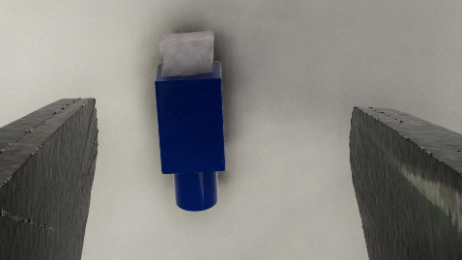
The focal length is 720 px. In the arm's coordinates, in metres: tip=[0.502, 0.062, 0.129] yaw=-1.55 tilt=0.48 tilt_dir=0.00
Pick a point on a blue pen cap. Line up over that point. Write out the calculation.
Blue pen cap: at (182, 62)
Spot straight below the gripper: (219, 35)
Gap right in the picture ~ -0.008 m
Gap up in the picture ~ -0.003 m
Picture right, in the arm's axes = (cos(yaw), sin(yaw)) = (cos(-1.55), sin(-1.55)) = (0.021, -1.000)
Picture up, in the arm's axes = (-sin(yaw), cos(yaw)) = (1.000, 0.021)
Move = gap right * picture right + gap up * picture up = -0.008 * (0.021, -1.000) + (-0.003) * (1.000, 0.021) = (-0.003, 0.008) m
Goal = tip + move = (0.502, 0.062) + (-0.003, 0.008) = (0.499, 0.070) m
Distance to move = sqrt((-0.003)**2 + 0.008**2) = 0.009 m
Lined up already (within 0.02 m)? 0.009 < 0.02, so yes
